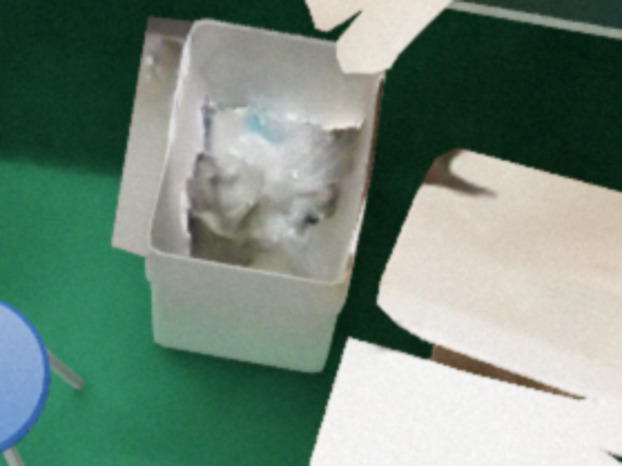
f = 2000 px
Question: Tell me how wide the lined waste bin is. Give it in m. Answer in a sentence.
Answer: Edge to edge, the lined waste bin spans about 0.42 meters.

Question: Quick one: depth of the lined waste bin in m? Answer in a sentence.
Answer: The lined waste bin sits 3.66 meters from the camera.

